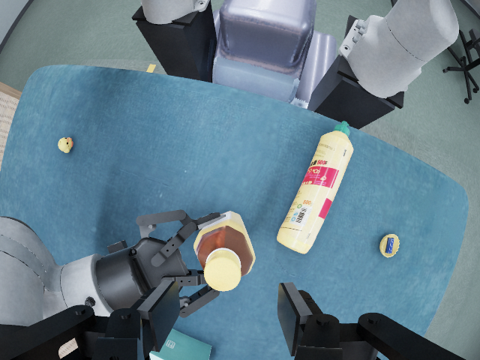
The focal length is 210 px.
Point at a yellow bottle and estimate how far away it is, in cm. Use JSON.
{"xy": [325, 180], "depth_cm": 30.4}
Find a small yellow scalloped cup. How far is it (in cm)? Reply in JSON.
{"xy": [394, 246], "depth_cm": 34.0}
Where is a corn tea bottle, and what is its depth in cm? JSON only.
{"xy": [223, 237], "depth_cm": 19.1}
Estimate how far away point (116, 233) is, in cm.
35.7
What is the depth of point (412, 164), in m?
0.36
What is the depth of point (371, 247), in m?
0.35
